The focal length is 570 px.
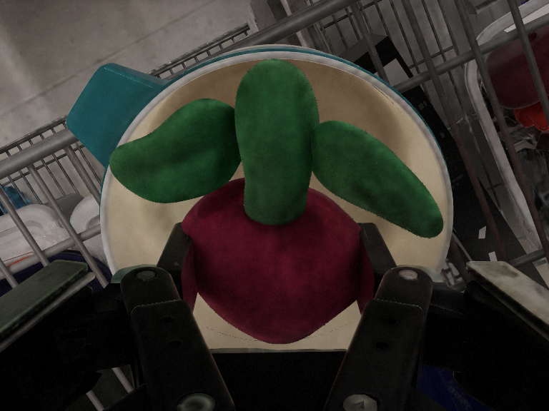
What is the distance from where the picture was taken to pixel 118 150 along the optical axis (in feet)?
0.467

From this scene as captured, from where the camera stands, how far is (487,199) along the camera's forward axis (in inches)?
29.62

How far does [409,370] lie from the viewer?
99 millimetres

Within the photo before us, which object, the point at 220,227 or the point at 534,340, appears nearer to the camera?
the point at 534,340

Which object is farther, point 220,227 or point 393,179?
point 220,227

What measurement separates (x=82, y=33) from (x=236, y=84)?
0.799 meters

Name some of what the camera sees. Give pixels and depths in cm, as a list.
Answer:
- magenta plush vegetable (277, 274): 15.9 cm

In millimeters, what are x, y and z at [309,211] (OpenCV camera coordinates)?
(10, 2, 162)

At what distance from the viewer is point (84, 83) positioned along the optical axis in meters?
0.970

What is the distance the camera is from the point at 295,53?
18.0cm

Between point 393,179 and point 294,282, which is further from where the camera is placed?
point 294,282

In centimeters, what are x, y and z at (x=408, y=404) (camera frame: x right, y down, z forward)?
(2.3, 3.5, 9.9)

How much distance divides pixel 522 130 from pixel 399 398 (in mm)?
722

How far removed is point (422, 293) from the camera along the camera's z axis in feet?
0.429

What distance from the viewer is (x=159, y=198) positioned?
0.492 ft

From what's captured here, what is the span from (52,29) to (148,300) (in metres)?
0.934

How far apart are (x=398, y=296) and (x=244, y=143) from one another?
0.167ft

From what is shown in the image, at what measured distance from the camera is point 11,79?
96.7 cm
